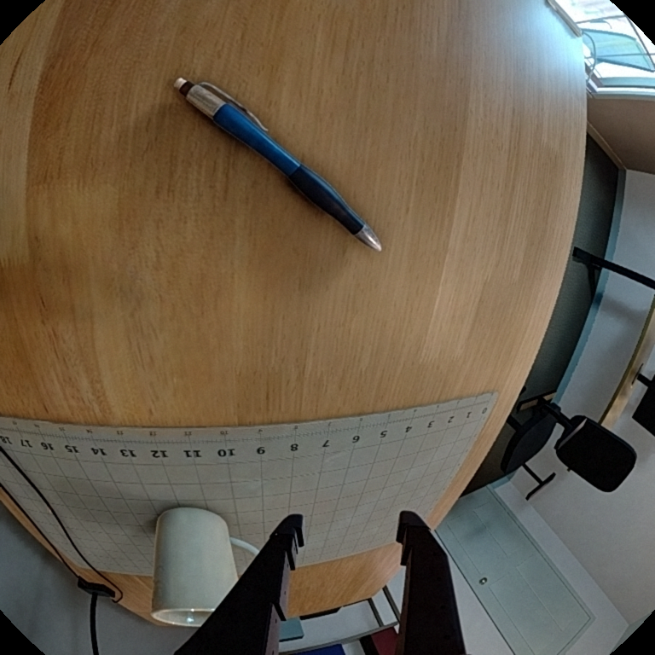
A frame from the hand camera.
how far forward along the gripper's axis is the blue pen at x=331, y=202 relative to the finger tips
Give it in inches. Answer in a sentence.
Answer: The axial distance from the jaws to the blue pen at x=331, y=202 is 3.0 in.
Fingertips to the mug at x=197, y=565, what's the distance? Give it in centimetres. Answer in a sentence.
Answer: The distance separating the mug at x=197, y=565 from the fingertips is 16.2 cm.
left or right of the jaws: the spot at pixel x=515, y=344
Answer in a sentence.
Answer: Relative to the end effector, the spot at pixel x=515, y=344 falls on the right.
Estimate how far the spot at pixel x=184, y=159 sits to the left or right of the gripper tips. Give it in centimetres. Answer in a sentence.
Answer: In the left-right direction, the spot at pixel x=184, y=159 is displaced from the claw by 7.3 cm to the left.
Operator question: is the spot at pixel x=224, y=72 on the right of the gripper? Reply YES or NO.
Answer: NO.
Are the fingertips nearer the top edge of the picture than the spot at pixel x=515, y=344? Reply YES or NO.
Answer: NO.
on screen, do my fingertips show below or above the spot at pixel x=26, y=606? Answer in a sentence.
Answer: In the image, the fingertips are above the spot at pixel x=26, y=606.
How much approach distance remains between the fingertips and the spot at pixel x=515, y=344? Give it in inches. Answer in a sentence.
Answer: The remaining forward travel before the fingers are even with the spot at pixel x=515, y=344 is 6.6 in.
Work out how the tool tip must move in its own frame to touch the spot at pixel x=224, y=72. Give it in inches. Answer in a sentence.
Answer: You'd move 2.2 in to the left, 7.3 in up and 2.3 in forward.
